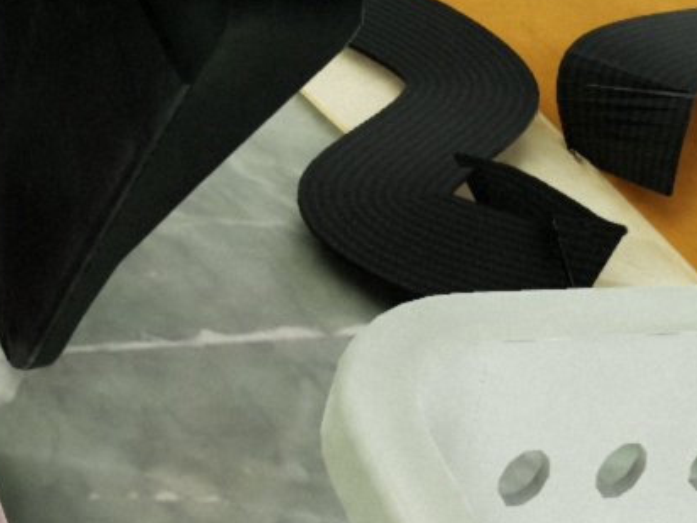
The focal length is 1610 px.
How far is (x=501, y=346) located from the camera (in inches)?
6.01

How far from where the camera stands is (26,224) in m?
0.229

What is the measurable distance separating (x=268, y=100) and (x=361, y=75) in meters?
0.155

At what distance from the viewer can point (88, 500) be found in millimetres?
236

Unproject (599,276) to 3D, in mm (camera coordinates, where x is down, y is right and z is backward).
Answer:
(3, 47, -313)

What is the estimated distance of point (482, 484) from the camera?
0.533 feet

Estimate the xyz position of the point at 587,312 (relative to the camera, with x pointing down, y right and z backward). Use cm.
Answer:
(0.5, 2.3, -15.8)

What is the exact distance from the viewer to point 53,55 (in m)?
0.218

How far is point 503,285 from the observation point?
0.960 feet

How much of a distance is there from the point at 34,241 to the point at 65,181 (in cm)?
1.3

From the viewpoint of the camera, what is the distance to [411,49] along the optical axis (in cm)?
36.0

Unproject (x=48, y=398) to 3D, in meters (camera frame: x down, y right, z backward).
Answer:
(0.022, -0.048, -0.253)

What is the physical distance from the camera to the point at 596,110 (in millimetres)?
341

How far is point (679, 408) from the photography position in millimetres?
166
